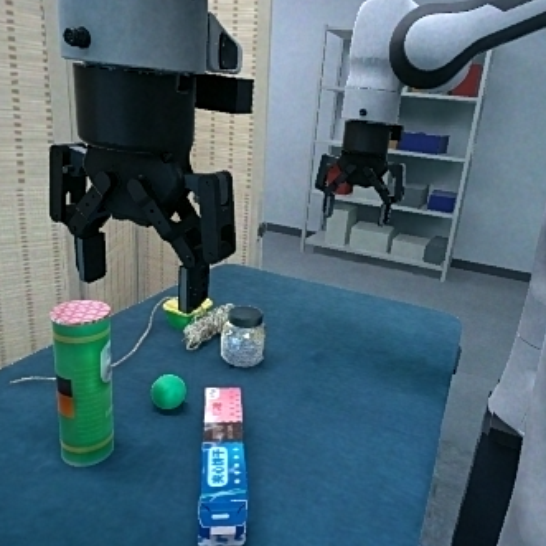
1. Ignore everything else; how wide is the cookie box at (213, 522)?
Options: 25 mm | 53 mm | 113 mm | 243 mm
53 mm
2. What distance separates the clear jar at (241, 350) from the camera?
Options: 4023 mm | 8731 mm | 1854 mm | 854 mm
854 mm
